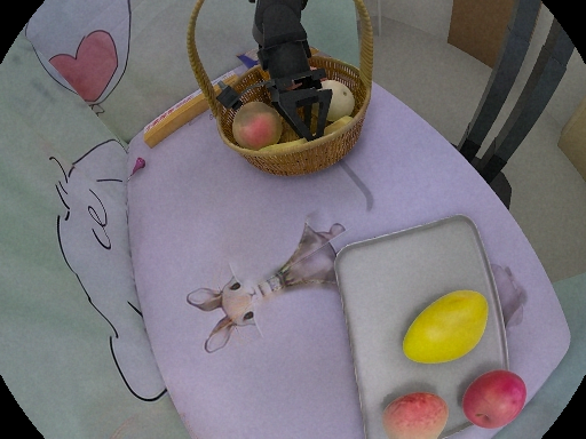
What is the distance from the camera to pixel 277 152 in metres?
0.273

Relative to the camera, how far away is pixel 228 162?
0.401m

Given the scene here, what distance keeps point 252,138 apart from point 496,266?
0.409 metres

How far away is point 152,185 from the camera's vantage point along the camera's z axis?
43.4 cm

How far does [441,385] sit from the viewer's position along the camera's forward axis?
0.190 m

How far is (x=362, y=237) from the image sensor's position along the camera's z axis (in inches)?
11.63

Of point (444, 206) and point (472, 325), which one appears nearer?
point (472, 325)

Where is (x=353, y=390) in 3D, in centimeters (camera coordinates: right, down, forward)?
(7.4, 21.2, 22.0)

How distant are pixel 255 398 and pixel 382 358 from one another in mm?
175

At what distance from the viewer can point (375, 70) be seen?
1.501 metres

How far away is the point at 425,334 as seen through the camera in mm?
183

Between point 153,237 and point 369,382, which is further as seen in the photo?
point 153,237

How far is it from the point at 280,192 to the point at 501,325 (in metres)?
0.384

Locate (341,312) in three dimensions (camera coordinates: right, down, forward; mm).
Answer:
(61, 116, 264)

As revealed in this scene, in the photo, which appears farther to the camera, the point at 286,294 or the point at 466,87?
the point at 466,87

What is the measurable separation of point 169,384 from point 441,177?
544mm

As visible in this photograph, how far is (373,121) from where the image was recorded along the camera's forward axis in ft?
1.203
